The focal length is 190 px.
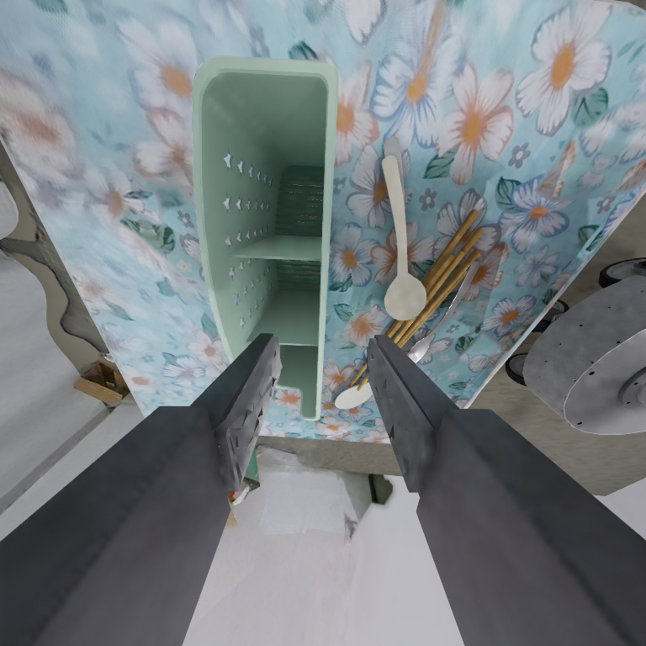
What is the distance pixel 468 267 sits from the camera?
23.5 cm

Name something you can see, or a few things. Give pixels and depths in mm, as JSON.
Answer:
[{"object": "small carton", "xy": [103, 389], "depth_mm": 942}, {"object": "mint green utensil holder", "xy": [260, 107], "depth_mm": 88}, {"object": "large white spoon", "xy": [342, 401], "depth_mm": 359}, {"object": "steel spoon", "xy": [420, 349], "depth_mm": 307}, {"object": "beige spoon", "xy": [412, 291], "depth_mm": 242}]

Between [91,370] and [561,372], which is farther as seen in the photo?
[91,370]

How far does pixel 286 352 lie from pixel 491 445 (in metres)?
0.22

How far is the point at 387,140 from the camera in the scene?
183 millimetres

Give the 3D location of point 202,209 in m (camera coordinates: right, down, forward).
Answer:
(-0.054, -0.051, 0.087)

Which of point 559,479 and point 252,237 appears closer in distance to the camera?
point 559,479

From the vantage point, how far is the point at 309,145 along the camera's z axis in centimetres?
13.3

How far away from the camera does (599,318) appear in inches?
20.39

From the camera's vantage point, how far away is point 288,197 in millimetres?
199

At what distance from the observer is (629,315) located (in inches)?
18.88

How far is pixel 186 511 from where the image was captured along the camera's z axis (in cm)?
2.5

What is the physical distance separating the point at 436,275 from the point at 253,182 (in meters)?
0.22

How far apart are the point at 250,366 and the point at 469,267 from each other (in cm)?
28.5

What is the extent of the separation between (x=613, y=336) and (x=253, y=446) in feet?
2.85

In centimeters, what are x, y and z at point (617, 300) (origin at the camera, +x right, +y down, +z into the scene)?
(77.8, -5.9, 50.9)

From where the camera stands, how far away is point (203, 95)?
0.07 meters

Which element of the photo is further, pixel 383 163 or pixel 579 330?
pixel 579 330
